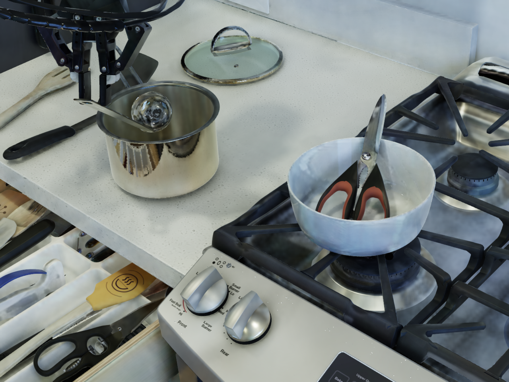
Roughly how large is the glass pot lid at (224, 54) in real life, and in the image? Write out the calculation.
Physical size ~ 18.0 cm
Edges: (182, 54), (283, 54)
Size in the image = 283 - 182 = 101 px
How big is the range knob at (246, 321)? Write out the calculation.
Physical size ~ 5.4 cm
Edges: (228, 336), (266, 306)
Size in the image = sqrt((266 - 228)**2 + (336 - 306)**2) = 48 px
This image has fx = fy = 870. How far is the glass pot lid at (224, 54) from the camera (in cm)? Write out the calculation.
Depth = focal length * physical size / size in the image = 870 * 18.0 / 101 = 155.0 cm
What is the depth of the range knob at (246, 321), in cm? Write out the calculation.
Depth = focal length * physical size / size in the image = 870 * 5.4 / 48 = 97.9 cm
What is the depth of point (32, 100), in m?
1.446
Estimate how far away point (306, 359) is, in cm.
93.6
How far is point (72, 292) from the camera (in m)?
1.253
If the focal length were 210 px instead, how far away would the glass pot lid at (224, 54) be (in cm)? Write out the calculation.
Depth = focal length * physical size / size in the image = 210 * 18.0 / 101 = 37.4 cm
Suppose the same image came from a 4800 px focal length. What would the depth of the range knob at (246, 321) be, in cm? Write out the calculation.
Depth = focal length * physical size / size in the image = 4800 * 5.4 / 48 = 540.0 cm
